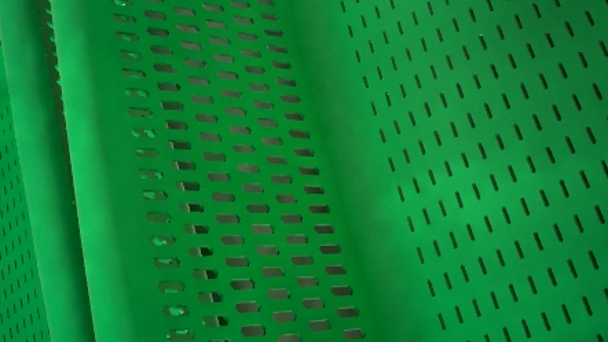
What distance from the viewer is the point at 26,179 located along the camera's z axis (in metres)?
0.276

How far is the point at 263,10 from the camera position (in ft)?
1.066

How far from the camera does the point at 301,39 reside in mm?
330

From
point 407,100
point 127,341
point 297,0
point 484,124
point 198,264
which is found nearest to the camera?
point 127,341

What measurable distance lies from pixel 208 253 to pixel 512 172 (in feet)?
0.463

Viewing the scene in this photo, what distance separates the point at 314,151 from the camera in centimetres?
30.6

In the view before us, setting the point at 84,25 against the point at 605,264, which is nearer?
the point at 605,264

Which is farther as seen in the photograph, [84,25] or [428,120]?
[428,120]

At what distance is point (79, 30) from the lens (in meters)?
0.271

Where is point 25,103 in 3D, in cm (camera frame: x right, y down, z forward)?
(-9.3, -2.2, 28.5)

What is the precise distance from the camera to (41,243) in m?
0.265

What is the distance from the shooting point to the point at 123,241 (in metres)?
0.245

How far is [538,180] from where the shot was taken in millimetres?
266

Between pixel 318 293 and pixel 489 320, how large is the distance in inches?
2.09

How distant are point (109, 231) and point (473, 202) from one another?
0.376 feet

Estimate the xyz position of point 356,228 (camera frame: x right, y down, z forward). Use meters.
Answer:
(0.018, 0.020, 0.301)

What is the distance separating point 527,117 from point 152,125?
117mm
